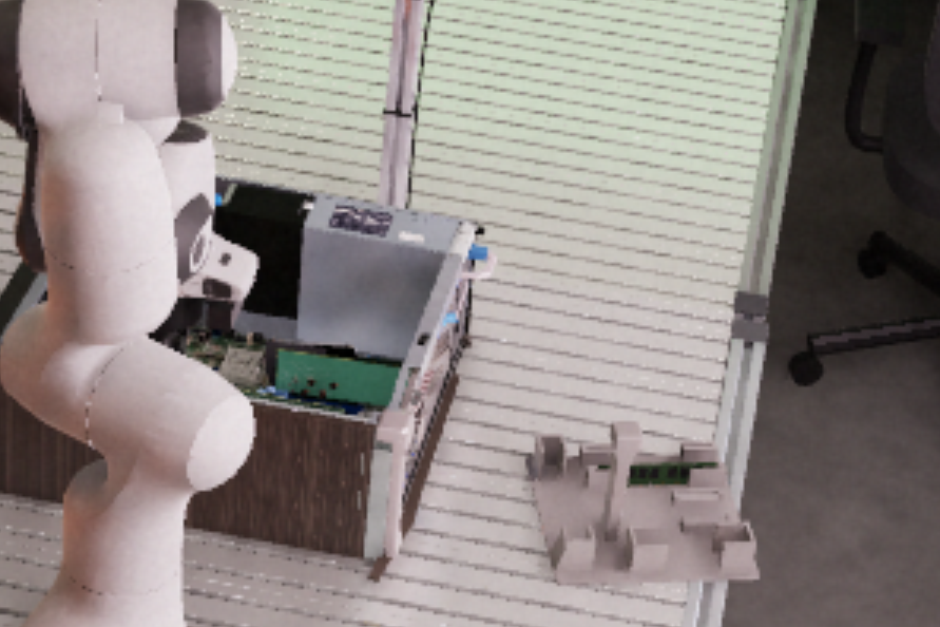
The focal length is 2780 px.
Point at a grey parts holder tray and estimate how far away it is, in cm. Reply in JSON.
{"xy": [593, 546], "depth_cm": 289.5}
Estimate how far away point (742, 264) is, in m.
3.417
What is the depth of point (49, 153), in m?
2.298
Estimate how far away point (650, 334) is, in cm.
327.6
